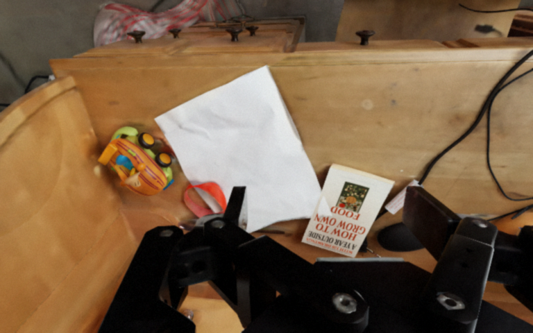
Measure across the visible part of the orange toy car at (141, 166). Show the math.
True size ~ 12.3 cm
Endpoints: (113, 135), (162, 189)
Size in pixels = sqrt((162 - 113)**2 + (189 - 135)**2) = 73 px
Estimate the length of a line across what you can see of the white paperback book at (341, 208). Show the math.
True size ~ 10.5 cm
Endpoints: (318, 200), (374, 221)
Size in pixels = sqrt((374 - 318)**2 + (221 - 200)**2) = 60 px
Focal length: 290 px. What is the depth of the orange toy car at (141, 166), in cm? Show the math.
Distance from the camera = focal length * true size / size in pixels = 290 * 12.3 / 73 = 48.9 cm
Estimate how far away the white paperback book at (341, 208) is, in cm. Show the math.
Distance from the camera = focal length * true size / size in pixels = 290 * 10.5 / 60 = 50.8 cm
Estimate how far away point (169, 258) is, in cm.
9.4
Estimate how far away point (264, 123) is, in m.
0.45
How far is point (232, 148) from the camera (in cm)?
48.8
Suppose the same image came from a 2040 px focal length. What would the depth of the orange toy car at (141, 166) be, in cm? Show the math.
Distance from the camera = focal length * true size / size in pixels = 2040 * 12.3 / 73 = 343.7 cm
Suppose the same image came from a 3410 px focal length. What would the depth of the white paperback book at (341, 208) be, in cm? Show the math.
Distance from the camera = focal length * true size / size in pixels = 3410 * 10.5 / 60 = 596.8 cm
